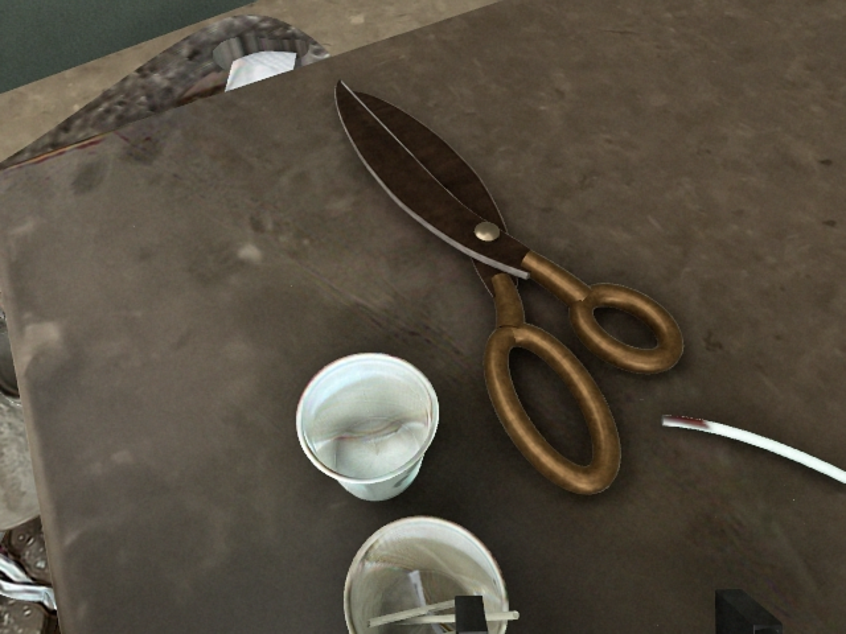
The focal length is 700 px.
What two moves in the plane perpendicular to the gripper's axis would put the TCP in line with the pale green cup @ x=344, y=432?
Answer: left: 8.2 centimetres and up: 3.0 centimetres
Compute the lateral displacement of the large scissors @ x=461, y=197 from the center of the fingertips.
Answer: left: 2.7 centimetres
How far apart are the jaw tips and the long white tube @ x=775, y=447?
Answer: 14.7 centimetres
how far do the fingers have to go forward to get to the large scissors @ x=461, y=197
Answer: 18.5 centimetres
